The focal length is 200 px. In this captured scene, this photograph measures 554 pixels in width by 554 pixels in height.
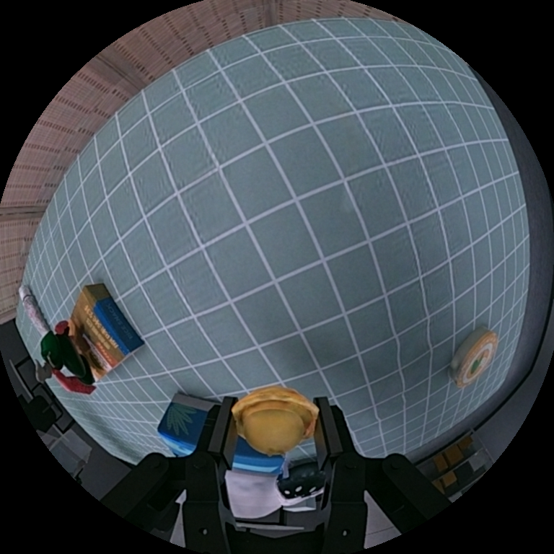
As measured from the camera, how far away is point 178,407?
16.0 centimetres

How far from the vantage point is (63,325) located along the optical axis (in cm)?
12.5

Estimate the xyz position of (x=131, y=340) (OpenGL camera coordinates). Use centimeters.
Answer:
(-14.8, -6.4, -15.6)

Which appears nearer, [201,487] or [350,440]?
[201,487]

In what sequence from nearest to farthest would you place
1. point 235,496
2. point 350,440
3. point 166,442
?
point 350,440 < point 235,496 < point 166,442

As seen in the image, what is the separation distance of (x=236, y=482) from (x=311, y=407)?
0.156 meters

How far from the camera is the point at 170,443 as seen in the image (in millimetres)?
124

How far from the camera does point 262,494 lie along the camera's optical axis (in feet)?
0.336

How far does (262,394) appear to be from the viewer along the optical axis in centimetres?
7.6

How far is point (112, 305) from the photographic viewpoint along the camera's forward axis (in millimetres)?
154

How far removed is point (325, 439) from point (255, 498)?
0.483 feet

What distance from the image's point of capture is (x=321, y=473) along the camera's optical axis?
7.01 inches

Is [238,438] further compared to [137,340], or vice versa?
[137,340]

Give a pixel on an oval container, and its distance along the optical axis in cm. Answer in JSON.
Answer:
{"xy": [478, 335], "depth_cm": 13.7}

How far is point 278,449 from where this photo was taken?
0.065 m

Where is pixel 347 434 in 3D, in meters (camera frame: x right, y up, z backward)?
(0.032, -0.072, -0.066)

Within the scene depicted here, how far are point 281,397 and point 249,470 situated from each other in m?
0.150

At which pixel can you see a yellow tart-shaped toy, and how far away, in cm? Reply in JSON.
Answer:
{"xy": [286, 420], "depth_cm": 7.1}

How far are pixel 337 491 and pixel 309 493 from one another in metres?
0.310
